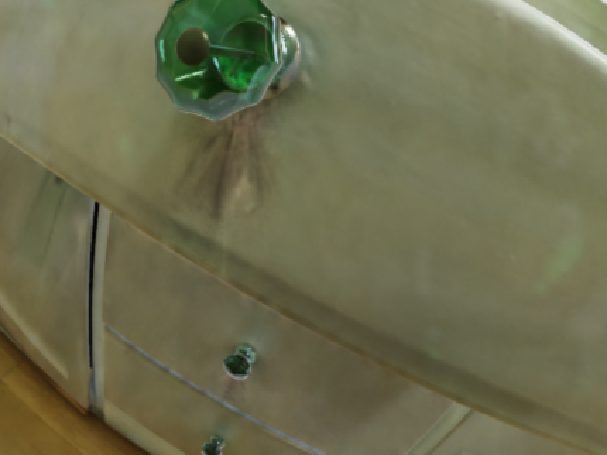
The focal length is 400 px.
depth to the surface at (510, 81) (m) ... 0.086
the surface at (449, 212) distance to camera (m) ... 0.103
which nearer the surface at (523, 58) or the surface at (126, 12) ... surface at (523, 58)
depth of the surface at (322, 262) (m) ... 0.120
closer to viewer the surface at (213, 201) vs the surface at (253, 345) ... surface at (213, 201)
